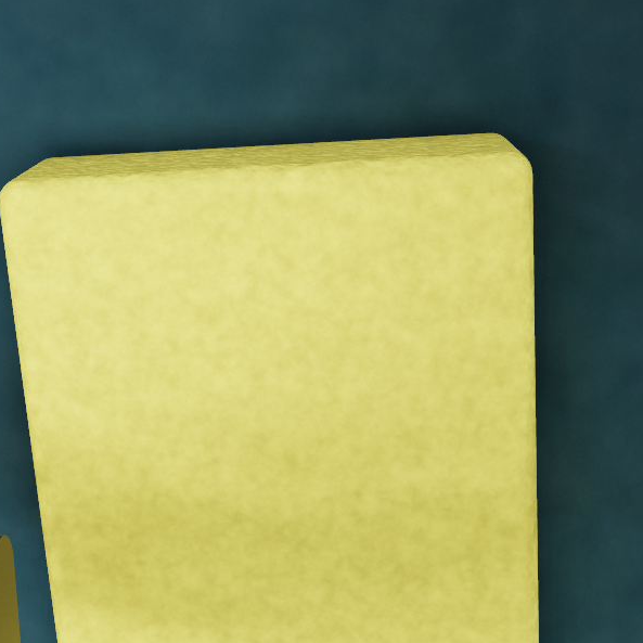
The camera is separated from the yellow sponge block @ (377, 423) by 177 millimeters.
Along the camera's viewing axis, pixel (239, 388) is 176 millimeters out.
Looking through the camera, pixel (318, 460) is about 179 millimeters away.
